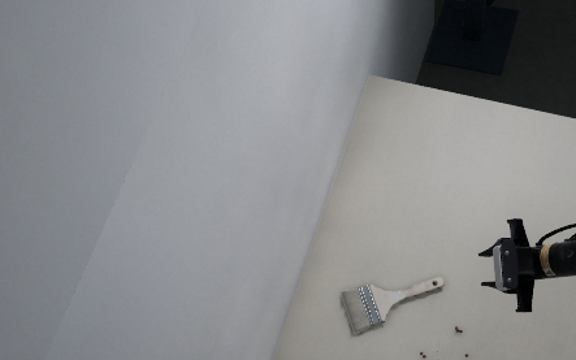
Q: Depth to the point at column 22, row 105, please. In cm, please.
A: approximately 54 centimeters
Q: Can you measure the point at column 390, row 20 to the paint brush seen at column 363, row 303, in cm?
A: approximately 82 centimeters
Q: Which is nearer to the camera, would you say: the point at column 390, row 20 or the point at column 498, row 167?
A: the point at column 498, row 167
Q: Give the depth of the paint brush seen at column 363, row 303 relative to the camera. In cm, please.
A: approximately 150 centimeters
Q: What's the depth of the point at column 53, row 264 in this frame, in cm?
A: approximately 63 centimeters
Q: Judging from the image, how far is the point at column 22, row 105 from the point at column 498, row 167, in cm?
A: approximately 127 centimeters
Q: For this image, determine the depth of the point at column 350, row 55. In cm, please.
A: approximately 151 centimeters
